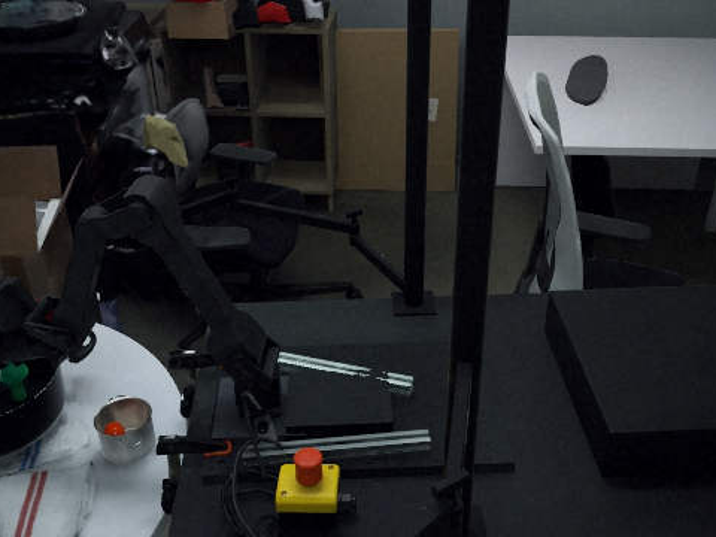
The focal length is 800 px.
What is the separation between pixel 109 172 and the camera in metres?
2.784

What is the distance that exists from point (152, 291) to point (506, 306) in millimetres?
1729

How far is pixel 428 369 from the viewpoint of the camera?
1.341 metres

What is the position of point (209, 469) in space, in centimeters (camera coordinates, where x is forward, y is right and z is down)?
(115.7, -21.3, 28.8)

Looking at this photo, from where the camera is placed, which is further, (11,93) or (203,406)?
(11,93)

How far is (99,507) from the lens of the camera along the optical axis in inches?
49.31

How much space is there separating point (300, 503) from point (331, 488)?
45 mm

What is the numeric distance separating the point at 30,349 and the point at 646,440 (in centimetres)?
89.2

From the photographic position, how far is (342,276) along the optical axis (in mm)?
3107

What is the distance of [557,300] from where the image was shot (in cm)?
137.1

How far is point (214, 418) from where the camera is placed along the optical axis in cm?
124.8

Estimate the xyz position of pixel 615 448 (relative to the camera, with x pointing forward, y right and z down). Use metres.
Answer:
(1.108, 0.356, 0.249)

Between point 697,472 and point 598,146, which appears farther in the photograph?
point 598,146

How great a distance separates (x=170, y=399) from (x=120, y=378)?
122 millimetres

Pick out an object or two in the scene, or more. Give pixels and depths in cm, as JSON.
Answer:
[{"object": "desk chair", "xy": [569, 245], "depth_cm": 177.1}, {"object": "red striped towel", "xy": [46, 504], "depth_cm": 124.8}, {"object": "metal container", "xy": [111, 446], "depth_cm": 130.8}, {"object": "yellow emergency stop box", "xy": [306, 503], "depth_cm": 105.0}]

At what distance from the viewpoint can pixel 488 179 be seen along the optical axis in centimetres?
78.2

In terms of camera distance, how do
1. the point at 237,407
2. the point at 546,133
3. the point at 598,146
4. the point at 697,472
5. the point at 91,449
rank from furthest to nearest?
1. the point at 598,146
2. the point at 546,133
3. the point at 91,449
4. the point at 237,407
5. the point at 697,472

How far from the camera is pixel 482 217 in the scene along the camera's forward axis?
0.802 metres
